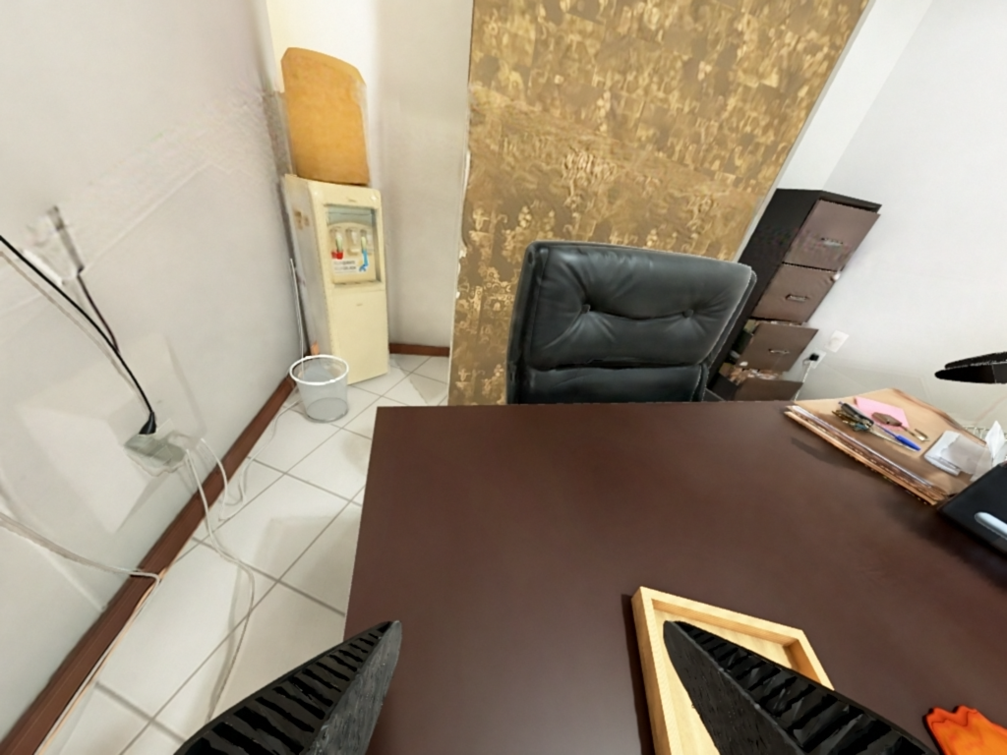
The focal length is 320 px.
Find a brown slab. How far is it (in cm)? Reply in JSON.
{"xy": [945, 496], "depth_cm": 51.0}
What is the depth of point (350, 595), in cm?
28.2
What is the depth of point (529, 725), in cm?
23.1
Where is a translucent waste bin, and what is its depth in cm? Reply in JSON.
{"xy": [327, 393], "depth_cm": 145.1}
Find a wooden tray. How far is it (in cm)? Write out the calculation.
Position in the image: (681, 604)
Endpoints: (651, 599), (797, 639)
Size in pixels = √((797 - 651)² + (639 - 599)²) = 151 px
Real size ≈ 13.4 cm
Distance = focal length × real size / size in pixels = 320 × 13.4 / 151 = 28.4 cm
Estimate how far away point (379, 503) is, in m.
0.36
